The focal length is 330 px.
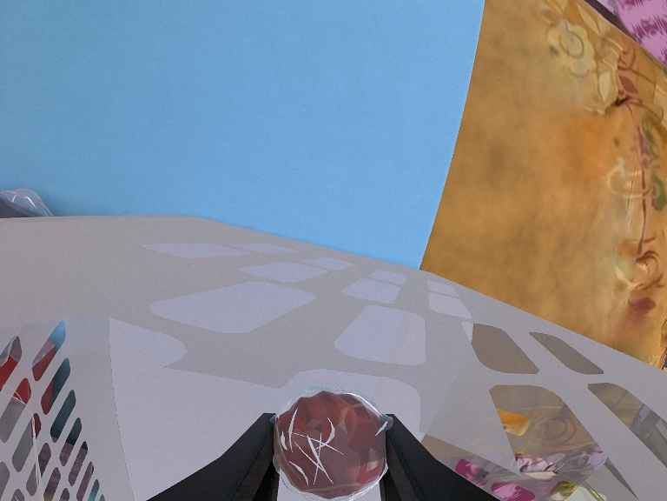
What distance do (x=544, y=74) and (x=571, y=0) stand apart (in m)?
0.171

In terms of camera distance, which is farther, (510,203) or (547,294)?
(547,294)

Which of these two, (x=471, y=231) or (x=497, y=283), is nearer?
(x=471, y=231)

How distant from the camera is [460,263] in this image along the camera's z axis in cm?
37.7

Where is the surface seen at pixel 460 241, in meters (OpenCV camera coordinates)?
(0.151, -0.011, 0.369)

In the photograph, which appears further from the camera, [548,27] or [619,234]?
[619,234]

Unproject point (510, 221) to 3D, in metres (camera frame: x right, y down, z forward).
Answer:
(0.223, -0.037, 0.371)

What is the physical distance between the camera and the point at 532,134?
34.6 centimetres

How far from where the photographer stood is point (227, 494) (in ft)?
0.165

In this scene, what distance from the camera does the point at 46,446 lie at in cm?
10.4

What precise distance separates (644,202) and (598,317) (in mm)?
233

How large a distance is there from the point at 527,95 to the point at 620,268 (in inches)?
13.66

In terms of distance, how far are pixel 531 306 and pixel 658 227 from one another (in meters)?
0.358

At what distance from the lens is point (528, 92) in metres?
0.331

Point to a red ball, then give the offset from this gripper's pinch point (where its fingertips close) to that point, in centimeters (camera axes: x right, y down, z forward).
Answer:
[332,452], offset (0.1, -0.7, -2.4)

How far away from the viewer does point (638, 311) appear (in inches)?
17.48

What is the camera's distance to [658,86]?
0.343 m

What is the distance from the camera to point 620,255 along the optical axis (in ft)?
1.351
